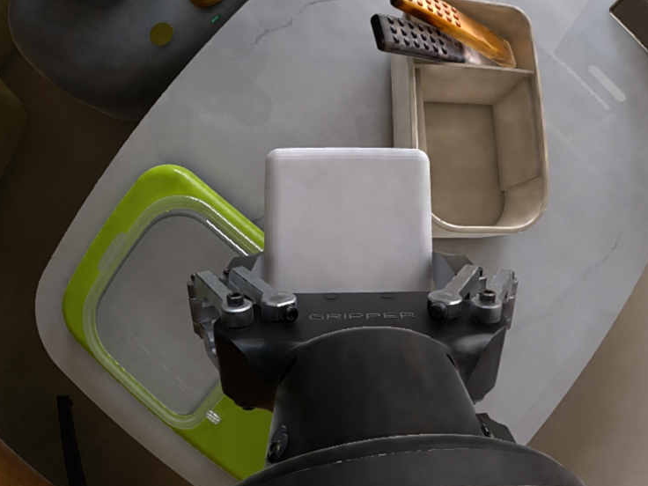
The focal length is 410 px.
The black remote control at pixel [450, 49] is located 21.5 centimetres from the end effector's fingertips.
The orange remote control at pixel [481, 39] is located 24.9 centimetres from the end effector's fingertips.
